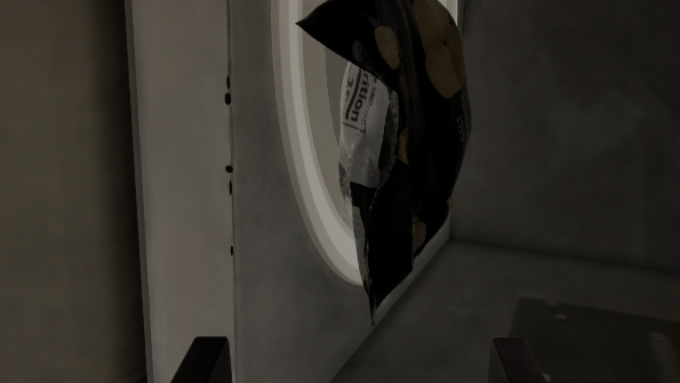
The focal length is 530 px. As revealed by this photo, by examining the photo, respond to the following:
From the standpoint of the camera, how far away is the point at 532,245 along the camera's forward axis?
46.9 cm

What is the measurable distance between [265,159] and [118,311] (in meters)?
0.085

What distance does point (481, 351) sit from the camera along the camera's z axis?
11.82 inches

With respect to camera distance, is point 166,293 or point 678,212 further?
point 678,212

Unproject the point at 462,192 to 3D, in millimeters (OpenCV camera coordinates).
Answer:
(114, 1, 486)

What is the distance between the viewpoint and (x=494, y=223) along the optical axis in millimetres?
479

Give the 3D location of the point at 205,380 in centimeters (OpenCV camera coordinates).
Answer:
(-2.6, 3.6, 10.3)

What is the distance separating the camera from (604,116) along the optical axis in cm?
42.4

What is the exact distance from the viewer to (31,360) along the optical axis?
0.177m

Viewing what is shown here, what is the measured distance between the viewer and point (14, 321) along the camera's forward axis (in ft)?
0.559

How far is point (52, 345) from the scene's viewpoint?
0.184m

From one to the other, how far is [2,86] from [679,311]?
1.322 feet

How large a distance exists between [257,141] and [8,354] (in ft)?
0.334

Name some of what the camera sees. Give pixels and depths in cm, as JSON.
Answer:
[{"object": "black packet", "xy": [410, 31], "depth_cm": 20.9}]

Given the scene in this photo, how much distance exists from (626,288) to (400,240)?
0.283 m

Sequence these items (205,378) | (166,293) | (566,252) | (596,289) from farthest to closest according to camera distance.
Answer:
(566,252)
(596,289)
(166,293)
(205,378)

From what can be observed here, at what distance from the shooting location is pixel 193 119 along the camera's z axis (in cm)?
17.1

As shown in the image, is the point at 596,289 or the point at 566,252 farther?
the point at 566,252
